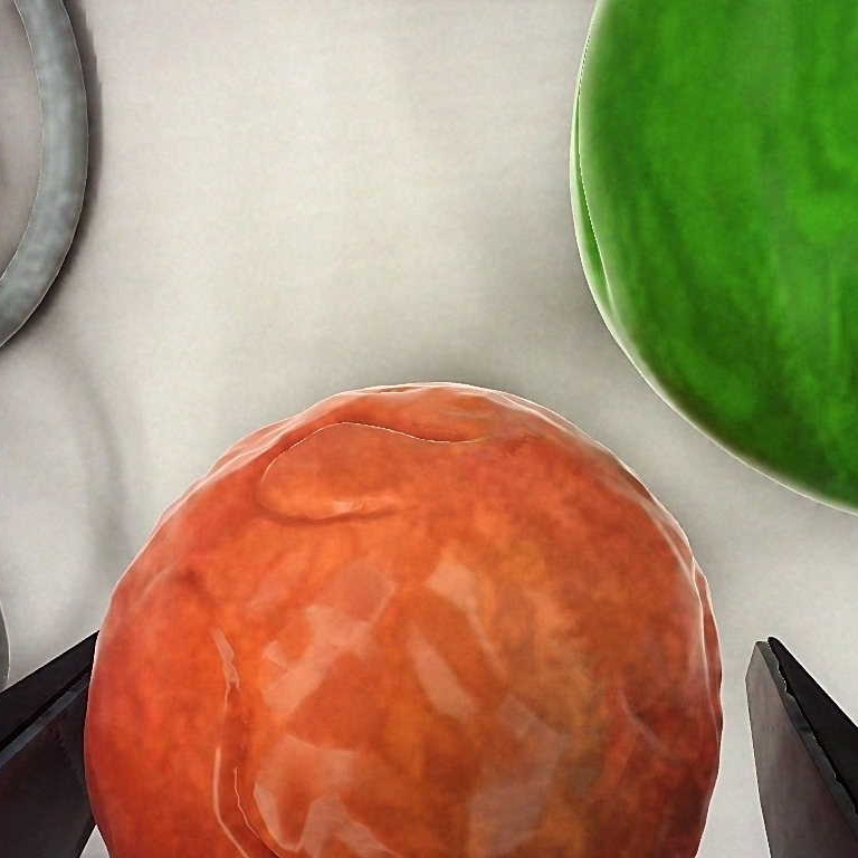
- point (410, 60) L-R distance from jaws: left 0.7 cm
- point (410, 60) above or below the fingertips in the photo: above
